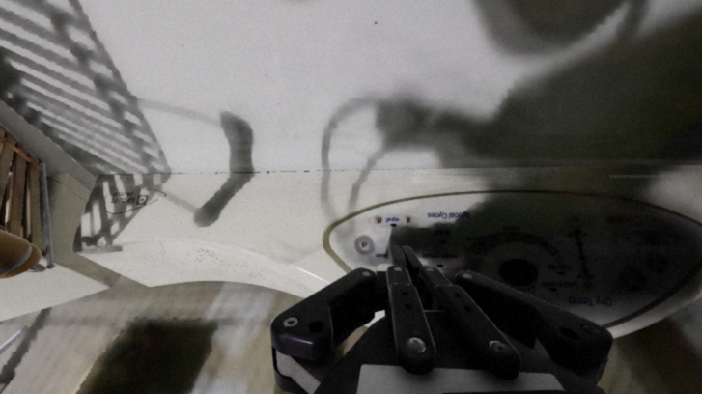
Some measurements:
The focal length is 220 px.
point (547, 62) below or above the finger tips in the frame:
Above
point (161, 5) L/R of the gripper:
Left
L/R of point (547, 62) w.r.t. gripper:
Right
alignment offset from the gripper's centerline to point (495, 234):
Right: 0.100 m and up: 0.004 m
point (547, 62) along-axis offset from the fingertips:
0.025 m
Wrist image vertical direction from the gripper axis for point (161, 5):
Up
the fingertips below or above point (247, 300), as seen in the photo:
Above
